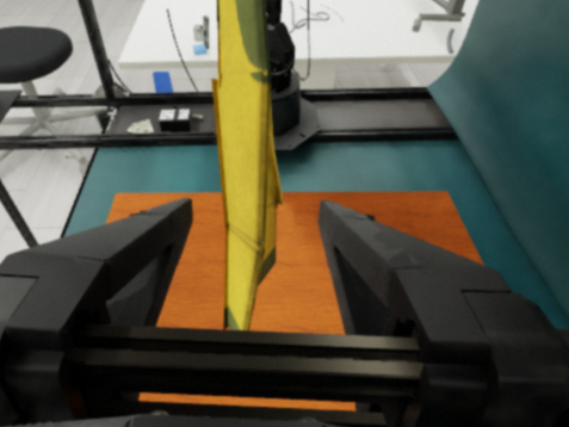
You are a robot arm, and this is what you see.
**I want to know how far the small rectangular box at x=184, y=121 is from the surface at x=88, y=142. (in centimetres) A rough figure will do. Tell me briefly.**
About 19 cm.

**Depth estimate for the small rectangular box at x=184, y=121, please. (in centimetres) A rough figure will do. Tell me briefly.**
78 cm from the camera.

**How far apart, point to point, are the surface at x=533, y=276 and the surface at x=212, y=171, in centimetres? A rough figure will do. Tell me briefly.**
Roughly 52 cm in a straight line.

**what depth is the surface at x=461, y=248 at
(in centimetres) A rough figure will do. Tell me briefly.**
Around 50 cm.

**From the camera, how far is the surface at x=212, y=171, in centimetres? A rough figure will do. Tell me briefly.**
Somewhere near 73 cm.

